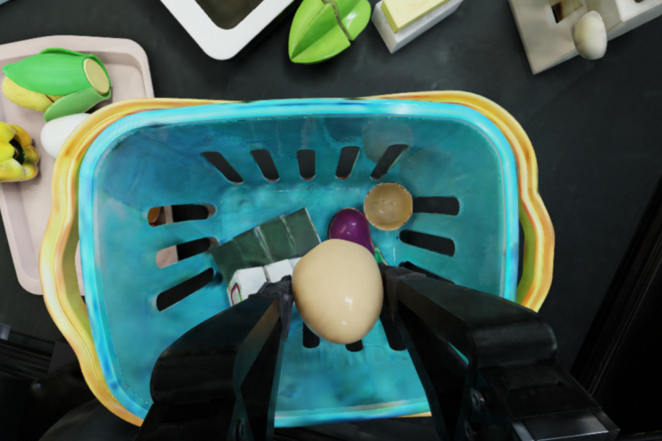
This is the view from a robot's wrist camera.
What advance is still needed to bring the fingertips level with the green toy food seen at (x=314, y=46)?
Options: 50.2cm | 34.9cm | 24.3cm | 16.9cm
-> 16.9cm
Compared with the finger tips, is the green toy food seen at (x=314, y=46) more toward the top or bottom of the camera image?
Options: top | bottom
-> top
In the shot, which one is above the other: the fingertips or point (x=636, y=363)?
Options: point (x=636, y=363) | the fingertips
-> the fingertips
